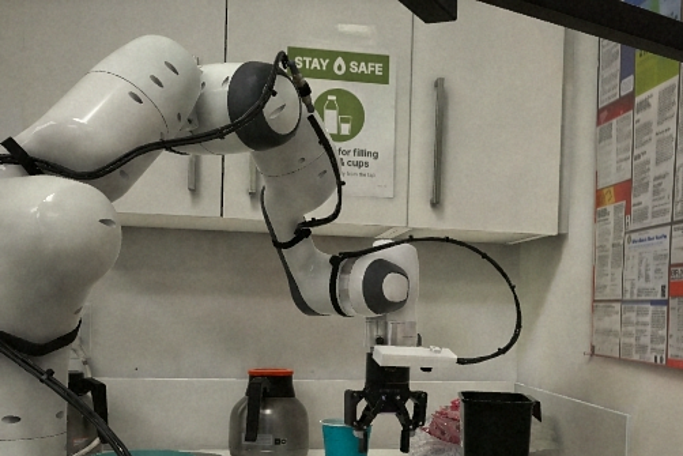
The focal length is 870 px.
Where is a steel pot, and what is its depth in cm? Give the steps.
Location: (279, 430)
Opposite edges: (230, 418), (308, 418)
Size in pixels = 308 - 230 = 78 px
Physical size ≈ 15.7 cm
Depth = focal length × physical size / size in pixels = 870 × 15.7 / 78 = 175.1 cm
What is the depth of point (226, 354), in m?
1.907
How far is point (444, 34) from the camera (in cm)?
166.5
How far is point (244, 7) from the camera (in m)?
1.585
